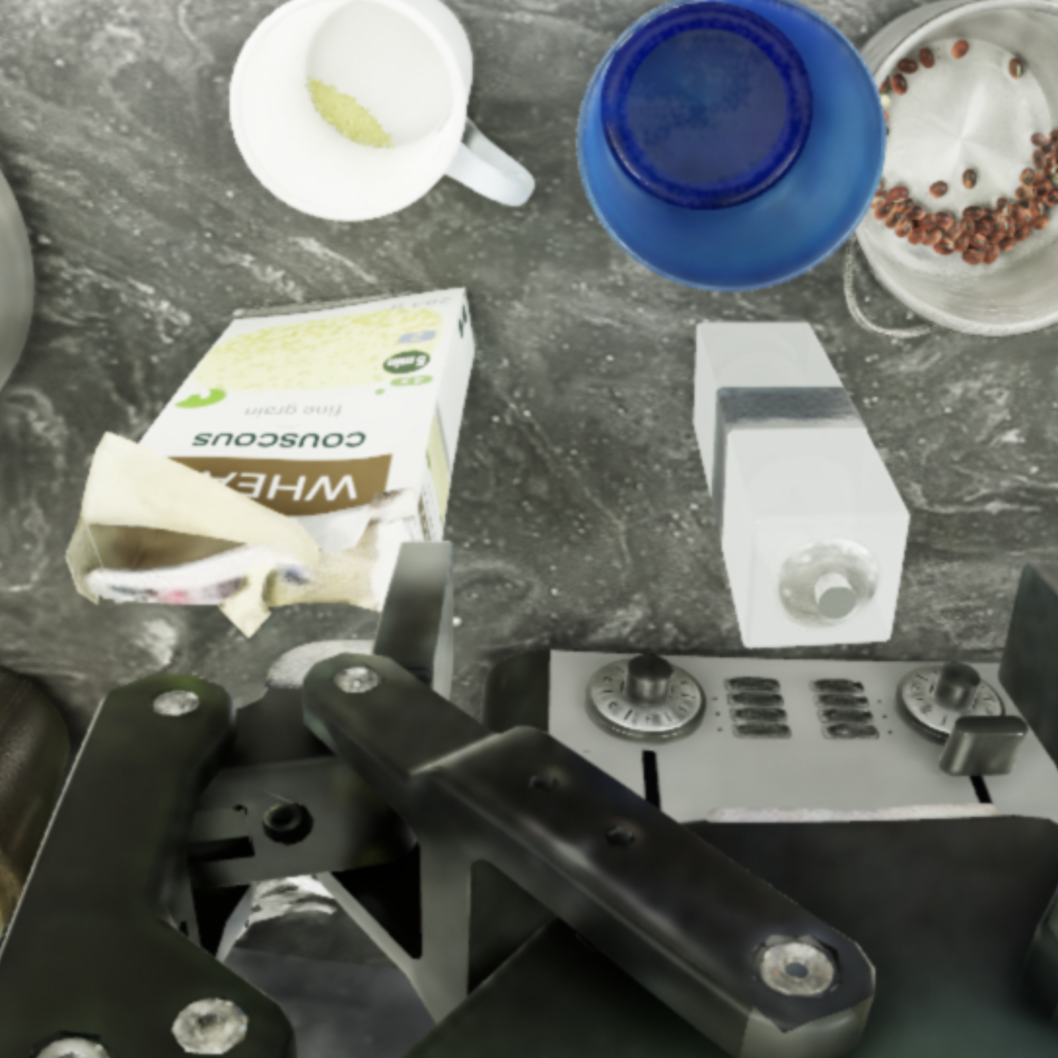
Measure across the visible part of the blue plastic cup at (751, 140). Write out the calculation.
True size ≈ 8.5 cm
Edge pixels: (578, 140), (886, 140)
Size in the image = 886 - 578 = 308 px
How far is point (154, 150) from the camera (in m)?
0.402
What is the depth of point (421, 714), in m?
0.106
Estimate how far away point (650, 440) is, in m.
0.459
